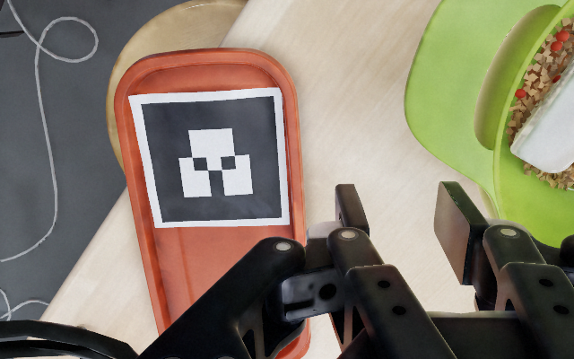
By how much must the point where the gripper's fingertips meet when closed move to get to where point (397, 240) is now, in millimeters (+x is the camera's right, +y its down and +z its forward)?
(37, 33, 144)

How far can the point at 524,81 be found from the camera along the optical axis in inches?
10.46

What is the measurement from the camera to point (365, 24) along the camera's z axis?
0.266 meters

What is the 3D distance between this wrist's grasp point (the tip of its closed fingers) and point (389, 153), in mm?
128

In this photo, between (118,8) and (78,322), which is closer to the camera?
(78,322)

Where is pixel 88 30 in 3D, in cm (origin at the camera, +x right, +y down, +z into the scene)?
(-54.1, -40.4, 121.2)

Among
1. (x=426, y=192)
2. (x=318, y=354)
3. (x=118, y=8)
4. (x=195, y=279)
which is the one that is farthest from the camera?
(x=118, y=8)

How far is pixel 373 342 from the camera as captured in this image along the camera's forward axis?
8.6 centimetres

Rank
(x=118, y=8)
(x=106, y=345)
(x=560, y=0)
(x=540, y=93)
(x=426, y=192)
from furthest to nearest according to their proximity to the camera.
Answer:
1. (x=118, y=8)
2. (x=426, y=192)
3. (x=540, y=93)
4. (x=560, y=0)
5. (x=106, y=345)

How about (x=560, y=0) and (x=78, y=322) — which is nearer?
(x=560, y=0)

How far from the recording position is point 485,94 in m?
0.212

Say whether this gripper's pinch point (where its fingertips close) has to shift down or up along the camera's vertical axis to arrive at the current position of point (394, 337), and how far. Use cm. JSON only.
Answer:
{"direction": "down", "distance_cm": 1.9}

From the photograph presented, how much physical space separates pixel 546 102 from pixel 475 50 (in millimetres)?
96

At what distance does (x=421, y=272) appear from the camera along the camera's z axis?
1.062 feet

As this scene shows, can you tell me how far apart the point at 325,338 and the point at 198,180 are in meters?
0.159

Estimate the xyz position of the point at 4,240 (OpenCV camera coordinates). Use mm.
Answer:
(-925, 201, 1455)

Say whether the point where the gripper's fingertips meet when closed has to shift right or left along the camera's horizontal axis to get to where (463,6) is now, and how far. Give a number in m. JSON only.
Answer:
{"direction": "right", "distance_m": 0.033}

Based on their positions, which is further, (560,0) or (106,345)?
(560,0)

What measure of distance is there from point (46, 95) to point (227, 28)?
3.092ft

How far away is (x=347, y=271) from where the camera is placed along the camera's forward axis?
0.354 feet

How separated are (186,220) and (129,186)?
45mm

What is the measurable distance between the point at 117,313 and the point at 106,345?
0.226 m

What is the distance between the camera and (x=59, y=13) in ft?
3.935

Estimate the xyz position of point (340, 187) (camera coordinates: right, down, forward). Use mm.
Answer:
(20, 3, 163)

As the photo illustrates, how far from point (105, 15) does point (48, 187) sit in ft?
1.832

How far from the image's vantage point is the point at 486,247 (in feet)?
0.400

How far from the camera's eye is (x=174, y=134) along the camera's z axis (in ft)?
0.947
